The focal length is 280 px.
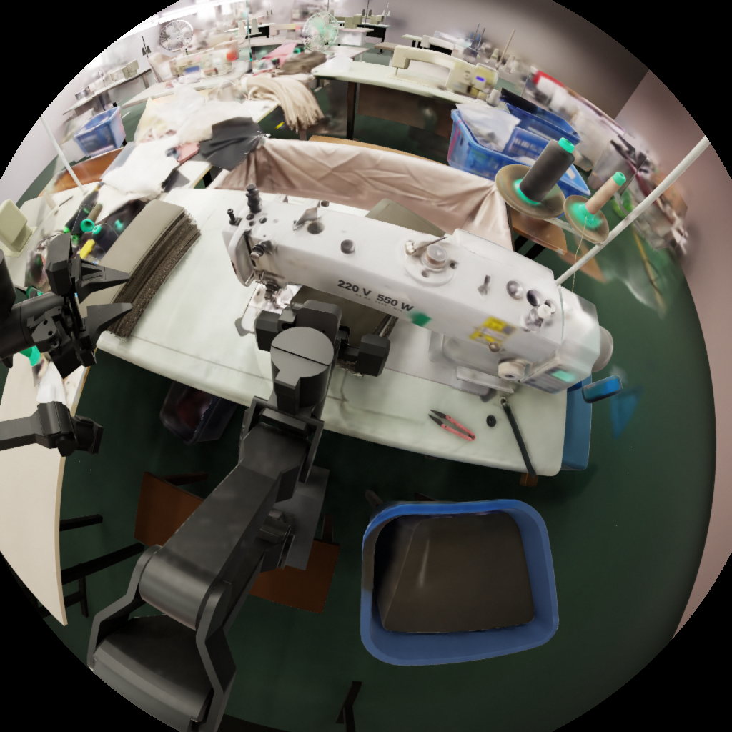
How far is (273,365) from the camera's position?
0.776 feet

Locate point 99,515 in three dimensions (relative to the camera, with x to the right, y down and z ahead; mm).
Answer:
(-1429, 804, 877)

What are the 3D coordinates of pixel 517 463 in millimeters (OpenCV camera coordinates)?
(310, 199, 496)

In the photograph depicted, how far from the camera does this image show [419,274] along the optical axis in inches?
12.53

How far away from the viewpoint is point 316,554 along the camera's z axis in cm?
66.7

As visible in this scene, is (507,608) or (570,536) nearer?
(507,608)

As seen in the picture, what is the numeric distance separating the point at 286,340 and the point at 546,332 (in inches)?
12.91

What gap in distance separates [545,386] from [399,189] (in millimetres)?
865

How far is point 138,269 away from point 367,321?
1.569 ft

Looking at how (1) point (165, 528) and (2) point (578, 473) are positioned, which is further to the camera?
(2) point (578, 473)

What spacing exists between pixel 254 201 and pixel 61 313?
0.277 m

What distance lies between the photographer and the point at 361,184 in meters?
0.916

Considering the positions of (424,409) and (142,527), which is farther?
(142,527)

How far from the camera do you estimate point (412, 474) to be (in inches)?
46.46

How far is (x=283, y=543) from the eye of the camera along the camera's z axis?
279mm

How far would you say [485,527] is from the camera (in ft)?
1.749

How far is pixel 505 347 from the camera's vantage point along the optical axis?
1.223ft

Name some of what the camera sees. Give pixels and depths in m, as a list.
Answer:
- blue crate (435, 649): 0.390 m
- black thread cone (552, 161): 0.271 m
- thread stand (585, 229): 0.355 m
- white sewing machine (461, 299): 0.325 m
